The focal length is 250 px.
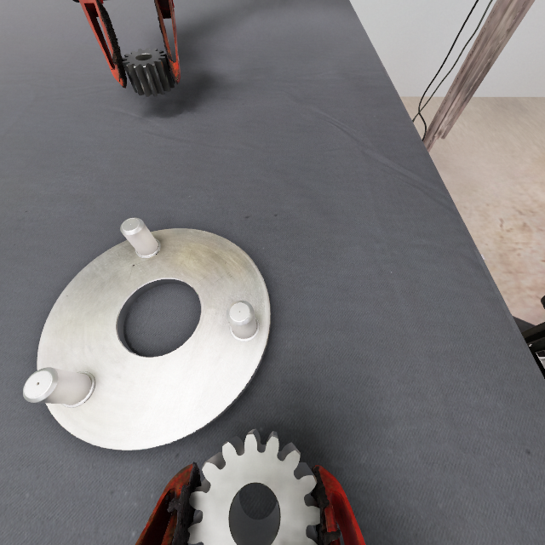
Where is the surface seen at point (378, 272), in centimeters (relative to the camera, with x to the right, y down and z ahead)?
(7.6, 0.0, 17.6)

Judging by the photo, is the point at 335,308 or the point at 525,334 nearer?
the point at 335,308

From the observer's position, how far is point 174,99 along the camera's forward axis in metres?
0.297

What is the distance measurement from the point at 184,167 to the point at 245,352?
0.611 feet

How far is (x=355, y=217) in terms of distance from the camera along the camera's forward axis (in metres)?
0.202

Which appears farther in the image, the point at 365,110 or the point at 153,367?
the point at 365,110

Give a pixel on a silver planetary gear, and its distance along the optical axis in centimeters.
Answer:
(232, 471), 8.0 centimeters

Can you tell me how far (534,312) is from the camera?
1.104 m

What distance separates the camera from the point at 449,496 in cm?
11.6

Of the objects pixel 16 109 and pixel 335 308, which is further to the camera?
pixel 16 109

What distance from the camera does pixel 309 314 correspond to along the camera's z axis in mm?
161

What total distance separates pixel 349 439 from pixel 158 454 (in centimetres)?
9.7

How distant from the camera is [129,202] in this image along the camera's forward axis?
0.693ft

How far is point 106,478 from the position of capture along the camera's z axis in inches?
4.69

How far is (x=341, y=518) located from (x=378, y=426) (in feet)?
0.203

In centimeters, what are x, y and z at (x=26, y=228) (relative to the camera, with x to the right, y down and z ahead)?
(-19.6, -3.5, 19.7)

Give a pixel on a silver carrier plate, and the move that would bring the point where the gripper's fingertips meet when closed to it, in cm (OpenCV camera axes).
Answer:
(121, 392), offset (-7.5, -1.2, 4.0)

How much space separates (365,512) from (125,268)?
0.191 metres

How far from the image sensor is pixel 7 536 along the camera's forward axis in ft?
0.358
